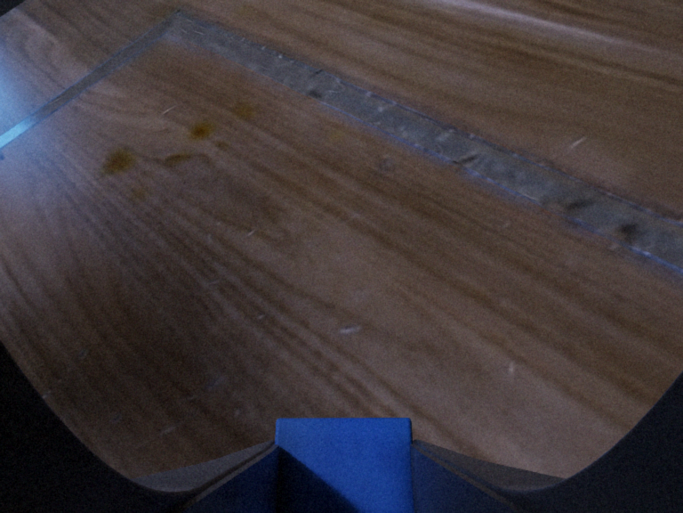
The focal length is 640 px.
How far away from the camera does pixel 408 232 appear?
288 mm

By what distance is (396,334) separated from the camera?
10.10 inches

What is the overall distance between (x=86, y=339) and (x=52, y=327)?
0.03m

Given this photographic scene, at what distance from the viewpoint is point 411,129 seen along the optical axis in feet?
1.09

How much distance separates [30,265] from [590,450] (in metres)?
0.30

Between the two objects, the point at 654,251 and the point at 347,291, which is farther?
the point at 347,291

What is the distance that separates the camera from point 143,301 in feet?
1.02

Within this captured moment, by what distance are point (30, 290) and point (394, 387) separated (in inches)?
8.36

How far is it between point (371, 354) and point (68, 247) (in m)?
0.20

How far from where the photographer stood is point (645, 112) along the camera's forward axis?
0.953ft

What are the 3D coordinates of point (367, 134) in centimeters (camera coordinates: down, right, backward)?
(-6.5, 1.4, -33.9)

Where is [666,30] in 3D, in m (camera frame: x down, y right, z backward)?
(-0.112, 0.162, -0.320)

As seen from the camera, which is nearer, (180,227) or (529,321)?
(529,321)

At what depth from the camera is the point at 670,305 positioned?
0.23 metres

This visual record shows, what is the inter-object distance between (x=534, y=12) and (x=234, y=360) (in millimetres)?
255

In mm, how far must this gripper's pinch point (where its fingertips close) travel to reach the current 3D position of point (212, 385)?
151

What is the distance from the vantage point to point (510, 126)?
1.021ft

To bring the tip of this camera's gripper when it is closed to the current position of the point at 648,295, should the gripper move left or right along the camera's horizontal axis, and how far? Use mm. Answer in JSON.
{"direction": "right", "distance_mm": 112}

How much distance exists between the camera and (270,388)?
0.26 metres

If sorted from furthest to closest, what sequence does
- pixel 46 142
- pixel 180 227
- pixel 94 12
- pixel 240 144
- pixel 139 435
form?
1. pixel 94 12
2. pixel 46 142
3. pixel 240 144
4. pixel 180 227
5. pixel 139 435

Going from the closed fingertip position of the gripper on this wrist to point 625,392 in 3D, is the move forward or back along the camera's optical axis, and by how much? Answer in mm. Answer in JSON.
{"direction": "forward", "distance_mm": 88}

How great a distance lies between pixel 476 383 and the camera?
0.23m

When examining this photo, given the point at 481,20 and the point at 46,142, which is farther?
the point at 46,142

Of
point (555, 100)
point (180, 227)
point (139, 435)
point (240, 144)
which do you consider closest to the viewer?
point (139, 435)

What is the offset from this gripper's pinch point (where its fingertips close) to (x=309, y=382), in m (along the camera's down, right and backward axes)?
(0.010, -0.012, -0.127)

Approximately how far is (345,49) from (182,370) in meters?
0.22

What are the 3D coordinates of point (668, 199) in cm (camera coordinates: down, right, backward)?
(-2.3, 13.1, -25.8)
